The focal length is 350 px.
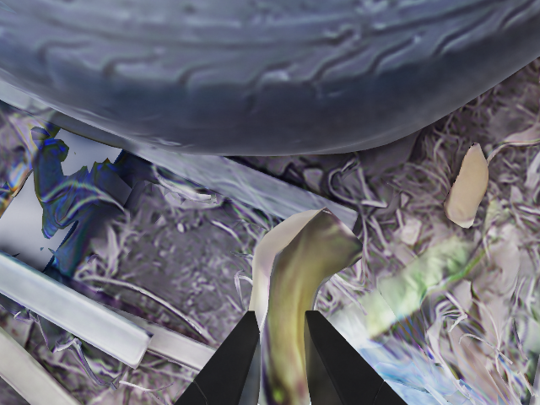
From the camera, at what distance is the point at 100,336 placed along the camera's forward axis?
0.288m

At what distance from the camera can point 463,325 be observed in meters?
0.320

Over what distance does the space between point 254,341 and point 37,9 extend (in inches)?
6.04

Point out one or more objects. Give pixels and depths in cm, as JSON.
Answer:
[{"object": "small tan scrap", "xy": [477, 175], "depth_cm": 31.7}, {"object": "flat pale strip", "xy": [44, 291], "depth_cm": 29.3}]

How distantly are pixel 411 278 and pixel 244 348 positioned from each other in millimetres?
271

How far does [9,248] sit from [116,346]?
141 mm

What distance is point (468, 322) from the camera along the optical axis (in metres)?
0.315

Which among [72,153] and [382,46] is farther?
[72,153]

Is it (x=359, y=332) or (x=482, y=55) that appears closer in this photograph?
(x=482, y=55)

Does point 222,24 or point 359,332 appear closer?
point 222,24

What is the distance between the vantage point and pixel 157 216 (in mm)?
334

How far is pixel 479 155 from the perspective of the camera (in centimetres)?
32.2

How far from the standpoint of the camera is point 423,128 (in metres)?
0.325

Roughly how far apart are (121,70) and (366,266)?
10.40 inches

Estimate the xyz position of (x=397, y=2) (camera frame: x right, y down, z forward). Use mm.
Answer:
(50, -78, 135)

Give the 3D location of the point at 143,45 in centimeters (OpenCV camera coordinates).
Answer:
(-5.1, -6.3, 13.9)

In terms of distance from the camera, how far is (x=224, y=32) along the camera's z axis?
0.445 feet

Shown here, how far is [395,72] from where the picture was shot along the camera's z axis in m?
0.144
